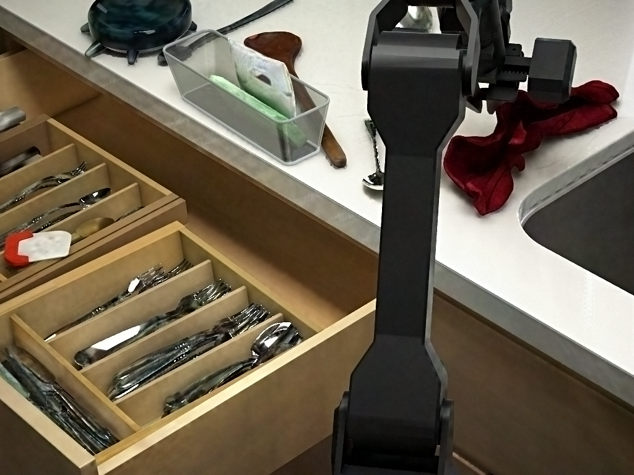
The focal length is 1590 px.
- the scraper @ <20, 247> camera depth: 1.86 meters.
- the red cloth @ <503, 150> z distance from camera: 1.67 meters.
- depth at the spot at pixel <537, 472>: 1.60 meters.
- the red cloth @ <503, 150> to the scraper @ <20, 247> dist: 0.58 meters.
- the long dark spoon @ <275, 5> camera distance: 2.00 meters.
